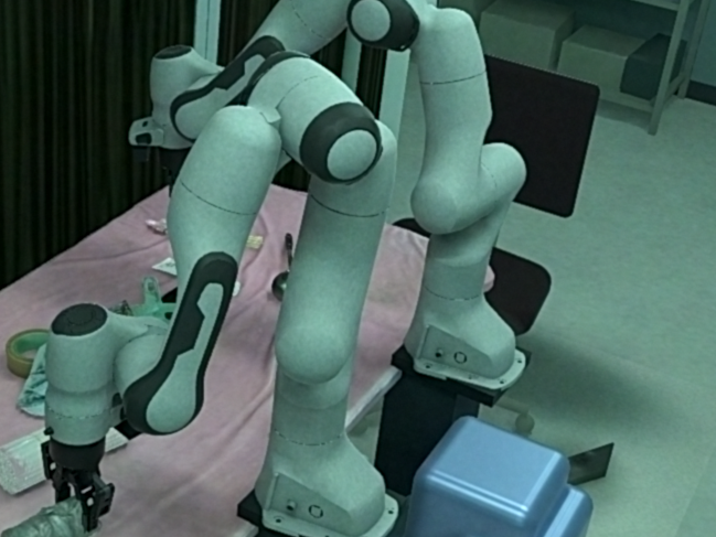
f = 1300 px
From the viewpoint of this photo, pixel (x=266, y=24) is seven feet away.
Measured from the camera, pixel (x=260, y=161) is five feet away.
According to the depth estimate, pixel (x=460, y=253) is seven feet from the camera.
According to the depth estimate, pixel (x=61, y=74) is nine feet from the camera.
